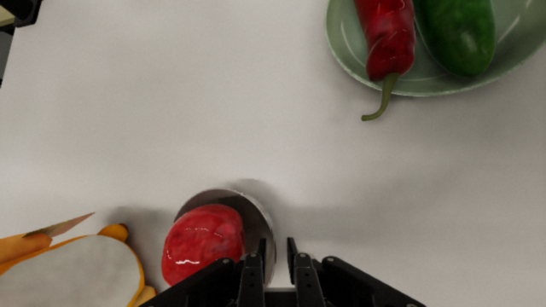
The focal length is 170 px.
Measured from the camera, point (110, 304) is 17.5 centimetres away.
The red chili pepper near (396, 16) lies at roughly 15.2 centimetres from the camera.
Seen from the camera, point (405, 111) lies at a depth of 18.6 centimetres.
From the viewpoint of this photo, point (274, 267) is 15.3 centimetres away.
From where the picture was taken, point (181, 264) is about 13.5 centimetres away.
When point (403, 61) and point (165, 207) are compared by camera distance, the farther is point (165, 207).
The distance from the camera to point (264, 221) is 20.5 centimetres.
